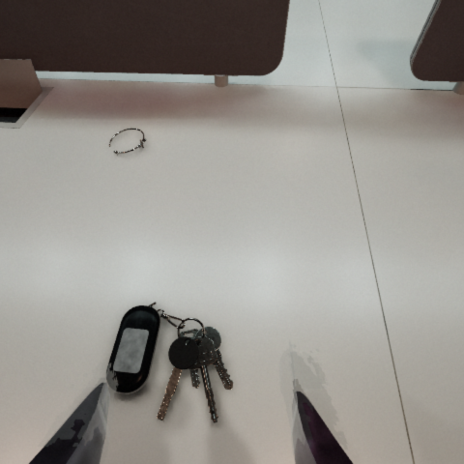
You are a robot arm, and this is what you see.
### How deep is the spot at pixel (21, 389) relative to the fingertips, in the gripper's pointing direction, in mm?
91 millimeters

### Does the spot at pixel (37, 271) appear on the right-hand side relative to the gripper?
no

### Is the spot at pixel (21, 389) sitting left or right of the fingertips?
left

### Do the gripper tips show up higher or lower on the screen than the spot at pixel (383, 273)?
lower

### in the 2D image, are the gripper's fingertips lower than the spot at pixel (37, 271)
yes

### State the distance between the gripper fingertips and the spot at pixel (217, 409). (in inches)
6.1 inches

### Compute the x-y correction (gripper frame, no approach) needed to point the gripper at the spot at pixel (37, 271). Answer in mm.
188 millimeters to the left and 86 millimeters down

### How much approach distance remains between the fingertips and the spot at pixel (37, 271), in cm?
19.2 centimeters

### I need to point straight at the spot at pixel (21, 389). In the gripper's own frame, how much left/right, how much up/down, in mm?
160 millimeters to the left and 134 millimeters down

